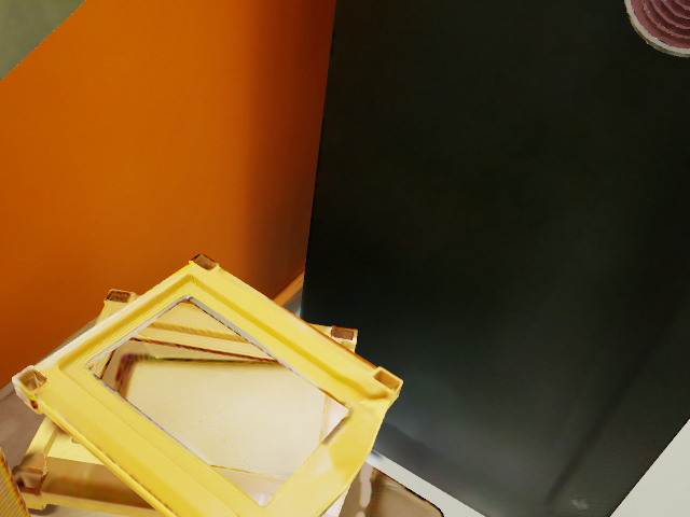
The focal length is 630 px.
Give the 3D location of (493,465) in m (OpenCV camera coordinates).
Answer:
(0.250, 0.350, 1.069)

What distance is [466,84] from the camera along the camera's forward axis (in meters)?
0.739

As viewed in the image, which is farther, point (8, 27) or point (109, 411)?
point (109, 411)

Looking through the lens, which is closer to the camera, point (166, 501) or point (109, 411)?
point (166, 501)

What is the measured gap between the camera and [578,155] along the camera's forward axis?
0.712 meters

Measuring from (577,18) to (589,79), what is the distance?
0.063 metres

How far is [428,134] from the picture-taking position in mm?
799

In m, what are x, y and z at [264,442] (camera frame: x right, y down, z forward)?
(-0.097, 0.222, 0.765)

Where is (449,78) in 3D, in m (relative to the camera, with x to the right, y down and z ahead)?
(0.122, -0.213, 0.746)

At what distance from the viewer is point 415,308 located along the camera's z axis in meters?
0.968

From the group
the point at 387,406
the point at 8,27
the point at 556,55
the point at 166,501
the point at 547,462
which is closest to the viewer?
the point at 8,27

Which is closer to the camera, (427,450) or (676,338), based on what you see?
(676,338)

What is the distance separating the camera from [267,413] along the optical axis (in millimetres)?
796

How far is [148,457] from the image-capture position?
0.652 metres

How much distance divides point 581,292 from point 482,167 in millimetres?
204

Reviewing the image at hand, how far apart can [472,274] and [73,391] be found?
52.3cm

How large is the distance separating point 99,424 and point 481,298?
51.7 cm

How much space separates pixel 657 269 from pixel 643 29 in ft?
1.575

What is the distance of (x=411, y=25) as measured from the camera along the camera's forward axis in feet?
2.421

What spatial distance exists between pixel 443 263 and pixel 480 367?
187 mm

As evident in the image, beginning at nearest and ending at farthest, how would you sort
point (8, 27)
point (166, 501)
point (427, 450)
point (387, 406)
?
point (8, 27) < point (166, 501) < point (387, 406) < point (427, 450)

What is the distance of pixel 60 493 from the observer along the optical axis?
64.1 cm

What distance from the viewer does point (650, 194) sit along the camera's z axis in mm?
694
